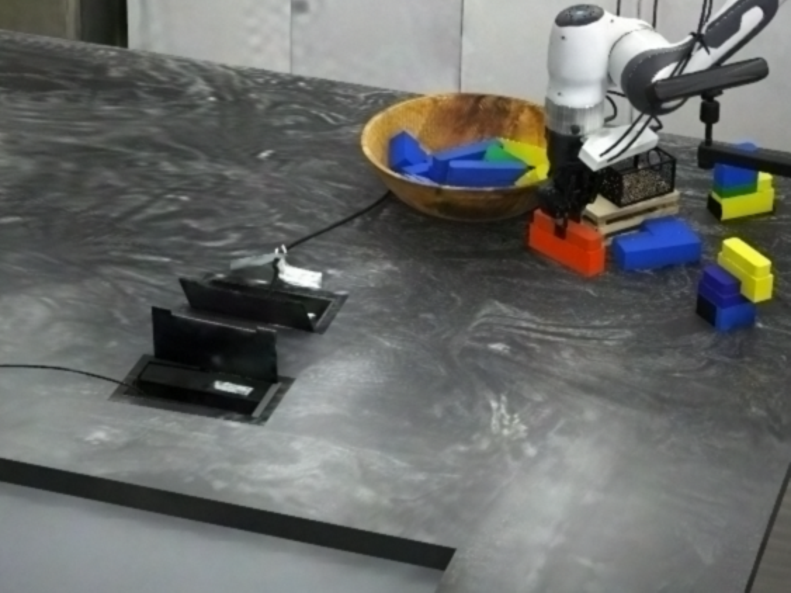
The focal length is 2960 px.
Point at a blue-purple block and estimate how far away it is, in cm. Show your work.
Location: (725, 285)
Edges: (703, 274), (742, 303)
Size in the image = sqrt((742 - 703)^2 + (303 - 274)^2) = 49 px
True size ≈ 7.2 cm
Distance = focal length * true size / size in the image = 2960 * 7.2 / 49 = 434.9 cm
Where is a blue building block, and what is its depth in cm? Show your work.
Location: (655, 246)
Edges: (615, 253), (702, 242)
Size in the image = sqrt((702 - 615)^2 + (253 - 242)^2) = 88 px
True size ≈ 13.6 cm
Distance = focal length * true size / size in the image = 2960 * 13.6 / 88 = 457.5 cm
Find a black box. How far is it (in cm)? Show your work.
Location: (167, 389)
Edges: (125, 377), (279, 402)
Size in the image = sqrt((279 - 125)^2 + (402 - 377)^2) = 156 px
True size ≈ 22.8 cm
Distance = focal length * true size / size in the image = 2960 * 22.8 / 156 = 432.6 cm
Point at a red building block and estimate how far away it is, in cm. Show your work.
Location: (587, 253)
Edges: (558, 261), (577, 223)
Size in the image = sqrt((577 - 558)^2 + (261 - 223)^2) = 42 px
True size ≈ 6.6 cm
Distance = focal length * true size / size in the image = 2960 * 6.6 / 42 = 465.1 cm
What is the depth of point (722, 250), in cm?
439.4
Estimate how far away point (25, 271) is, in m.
4.505
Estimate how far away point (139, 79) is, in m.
5.116
